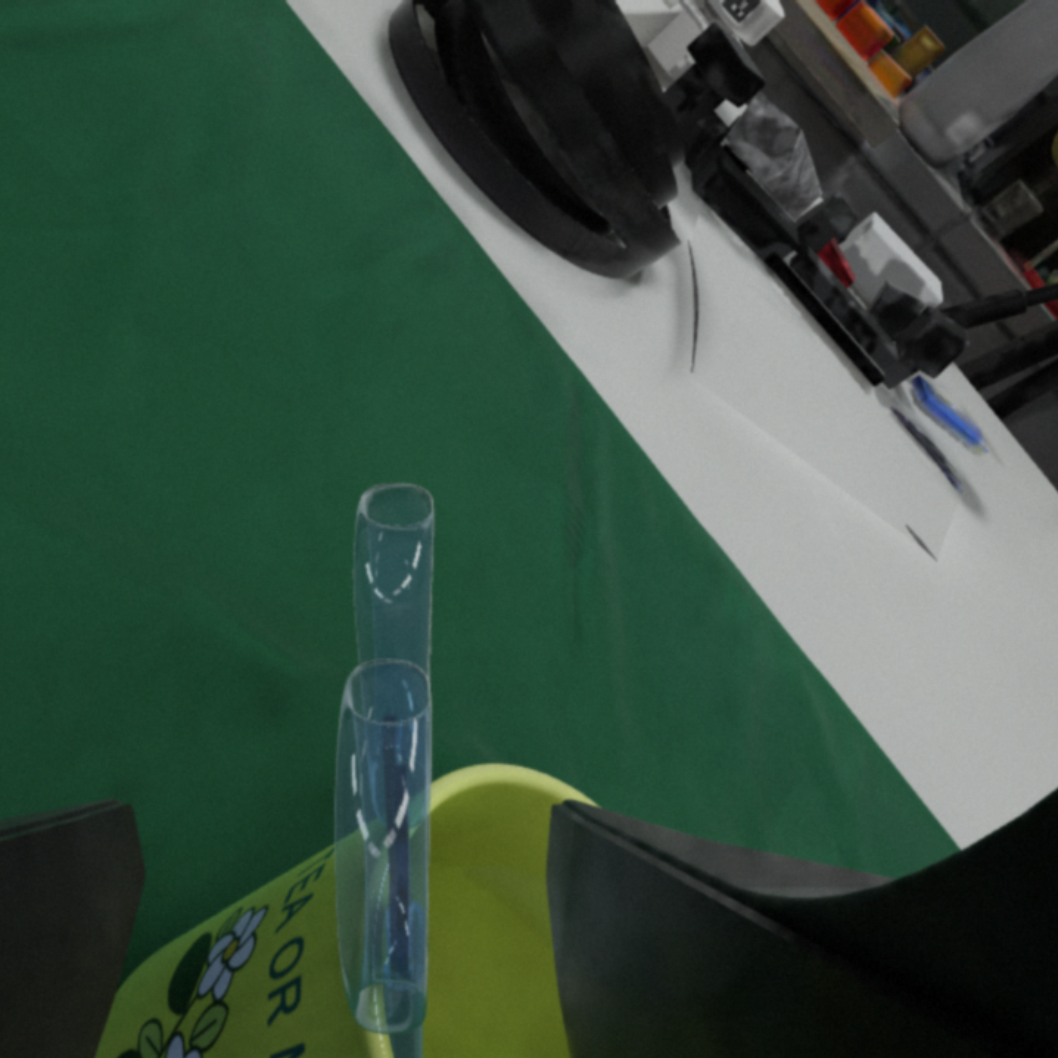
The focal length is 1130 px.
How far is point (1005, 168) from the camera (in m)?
1.536
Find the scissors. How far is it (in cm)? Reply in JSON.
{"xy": [395, 870], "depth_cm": 10.4}
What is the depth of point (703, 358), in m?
0.739
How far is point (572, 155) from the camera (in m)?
0.608
